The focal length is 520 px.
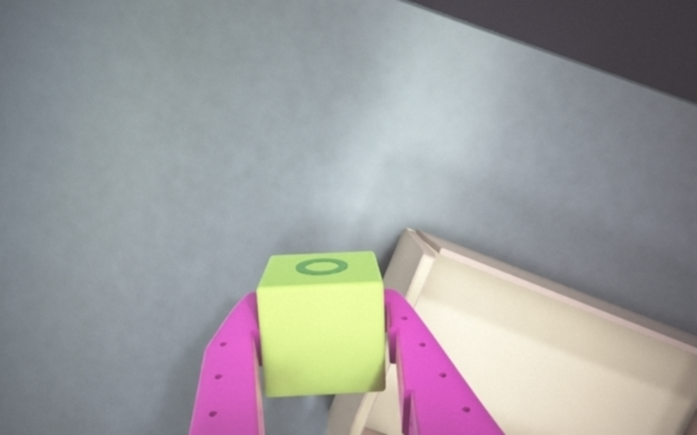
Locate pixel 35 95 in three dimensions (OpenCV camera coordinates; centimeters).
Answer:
(-13.1, -5.1, 22.0)

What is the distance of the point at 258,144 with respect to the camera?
0.740 feet

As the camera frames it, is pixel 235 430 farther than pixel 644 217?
No

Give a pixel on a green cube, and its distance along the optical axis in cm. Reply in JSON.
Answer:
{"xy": [307, 328], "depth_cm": 12.9}

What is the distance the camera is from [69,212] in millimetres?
227

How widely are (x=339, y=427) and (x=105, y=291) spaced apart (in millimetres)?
119

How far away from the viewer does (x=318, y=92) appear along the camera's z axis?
0.732ft

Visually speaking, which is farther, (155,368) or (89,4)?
(155,368)

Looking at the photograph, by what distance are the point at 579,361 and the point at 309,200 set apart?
0.476ft

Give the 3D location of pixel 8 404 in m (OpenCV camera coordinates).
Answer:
(-0.156, 0.086, 0.240)

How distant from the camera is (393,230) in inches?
9.18

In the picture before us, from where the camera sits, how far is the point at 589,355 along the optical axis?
0.242 meters

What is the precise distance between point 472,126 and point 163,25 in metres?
0.137

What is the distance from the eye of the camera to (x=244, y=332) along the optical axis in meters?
0.129

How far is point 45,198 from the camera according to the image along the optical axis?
8.90 inches

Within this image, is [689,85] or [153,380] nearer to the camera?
[153,380]

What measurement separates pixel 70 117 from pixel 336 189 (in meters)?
0.117

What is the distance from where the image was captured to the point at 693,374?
24.5cm
